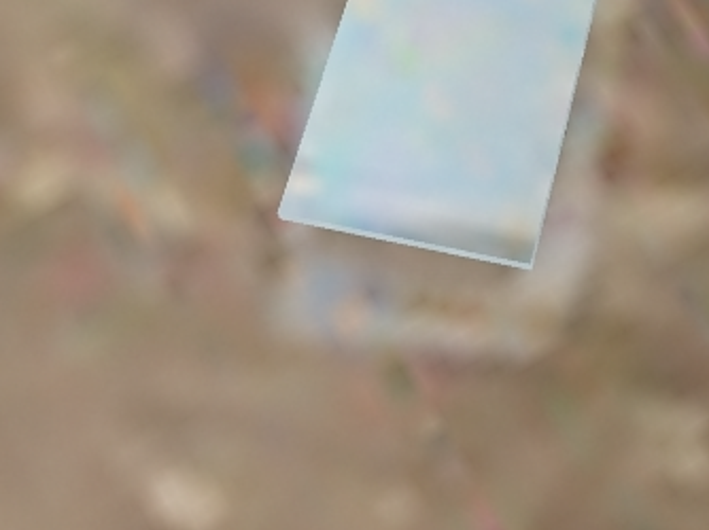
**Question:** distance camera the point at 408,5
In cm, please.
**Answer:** 31.0 centimeters

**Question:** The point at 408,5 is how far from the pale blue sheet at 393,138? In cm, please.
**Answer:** 1.6 centimeters

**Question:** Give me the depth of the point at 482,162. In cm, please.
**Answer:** 30.3 centimeters

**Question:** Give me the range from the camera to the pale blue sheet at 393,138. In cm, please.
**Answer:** 30.5 centimeters

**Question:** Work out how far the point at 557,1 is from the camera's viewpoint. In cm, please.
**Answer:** 30.8 centimeters

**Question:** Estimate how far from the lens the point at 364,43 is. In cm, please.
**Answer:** 30.9 centimeters

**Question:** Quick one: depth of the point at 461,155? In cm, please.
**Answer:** 30.3 centimeters

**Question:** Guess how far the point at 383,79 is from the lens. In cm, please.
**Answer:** 30.8 centimeters

